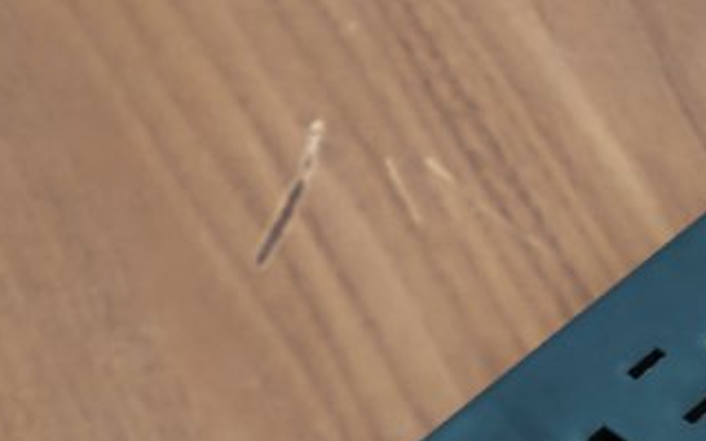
Question: What's the range from the camera to the spot at pixel (193, 166)?
Answer: 56.4 centimeters

Question: What's the range from the camera to the spot at pixel (212, 393)?
Answer: 52.5 centimeters

Question: What's the range from the camera to the spot at pixel (193, 104)?
Answer: 57.6 centimeters

Question: What's the range from the camera to the spot at pixel (301, 49)?
Answer: 58.4 centimeters

Question: What's the range from the camera to the spot at pixel (477, 104)?
Answer: 57.0 centimeters

Question: What's the range from the camera to the spot at pixel (448, 250)?
Answer: 54.4 centimeters

